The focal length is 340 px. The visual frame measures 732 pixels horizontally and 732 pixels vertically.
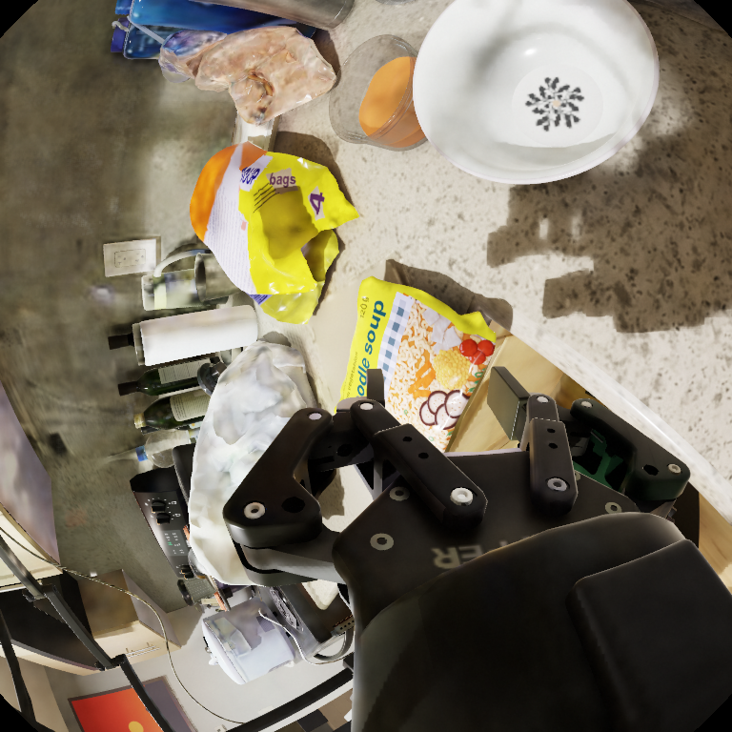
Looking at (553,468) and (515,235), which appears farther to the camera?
(515,235)

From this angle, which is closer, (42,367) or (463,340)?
(463,340)

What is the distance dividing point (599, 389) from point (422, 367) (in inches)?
4.99

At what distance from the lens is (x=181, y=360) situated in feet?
2.557

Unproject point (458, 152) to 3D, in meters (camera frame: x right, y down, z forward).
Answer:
(0.052, -0.119, 0.159)

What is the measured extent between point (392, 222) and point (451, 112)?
126 mm

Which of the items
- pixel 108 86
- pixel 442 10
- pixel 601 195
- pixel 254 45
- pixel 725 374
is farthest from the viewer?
pixel 108 86

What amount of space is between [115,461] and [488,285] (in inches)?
42.10

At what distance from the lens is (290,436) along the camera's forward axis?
0.104 meters

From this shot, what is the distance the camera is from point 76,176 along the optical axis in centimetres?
38.4

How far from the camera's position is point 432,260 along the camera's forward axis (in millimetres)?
264

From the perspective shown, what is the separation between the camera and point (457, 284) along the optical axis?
250mm

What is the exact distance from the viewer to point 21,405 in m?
0.512

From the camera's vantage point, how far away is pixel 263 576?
0.075 metres

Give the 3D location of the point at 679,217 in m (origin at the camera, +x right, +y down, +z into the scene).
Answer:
(0.174, -0.082, 0.117)

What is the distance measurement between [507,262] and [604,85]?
144 mm

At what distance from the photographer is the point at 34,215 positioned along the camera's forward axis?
363mm

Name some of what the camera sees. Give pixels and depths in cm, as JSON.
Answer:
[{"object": "translucent white container", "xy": [254, 656], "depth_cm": 71.8}, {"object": "white bowl", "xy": [507, 56], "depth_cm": 14.7}, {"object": "dark green bottle", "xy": [170, 416], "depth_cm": 70.4}, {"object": "white cylindrical container", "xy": [233, 328], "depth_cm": 53.1}, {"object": "yellow food packet", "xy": [270, 193], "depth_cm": 32.6}]
